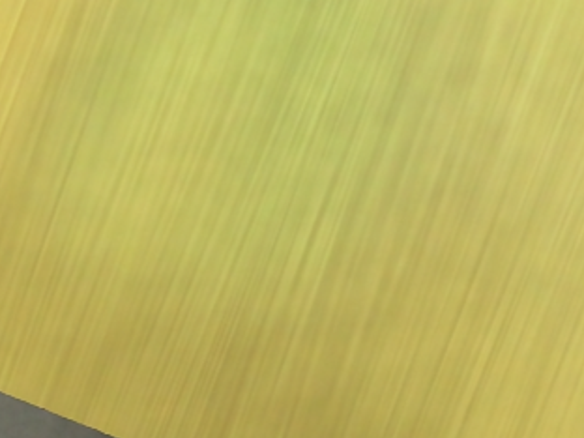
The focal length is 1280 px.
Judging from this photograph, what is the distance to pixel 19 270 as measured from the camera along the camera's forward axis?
0.707 metres

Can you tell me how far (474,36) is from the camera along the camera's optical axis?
2.221 ft

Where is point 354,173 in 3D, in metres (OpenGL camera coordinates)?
(0.034, 0.025, -0.687)

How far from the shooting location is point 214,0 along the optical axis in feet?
2.258

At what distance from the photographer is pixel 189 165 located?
0.695 m

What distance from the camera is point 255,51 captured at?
688 millimetres

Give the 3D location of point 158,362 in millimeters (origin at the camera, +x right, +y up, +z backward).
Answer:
(-71, -77, -703)

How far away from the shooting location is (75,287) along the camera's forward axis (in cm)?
70.4

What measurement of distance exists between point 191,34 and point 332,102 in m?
0.084

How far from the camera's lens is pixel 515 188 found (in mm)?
680

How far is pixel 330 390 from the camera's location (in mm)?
695

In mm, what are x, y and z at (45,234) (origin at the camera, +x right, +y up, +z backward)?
(-132, -8, -704)

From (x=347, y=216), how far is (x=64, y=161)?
0.508ft

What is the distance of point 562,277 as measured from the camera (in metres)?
0.681
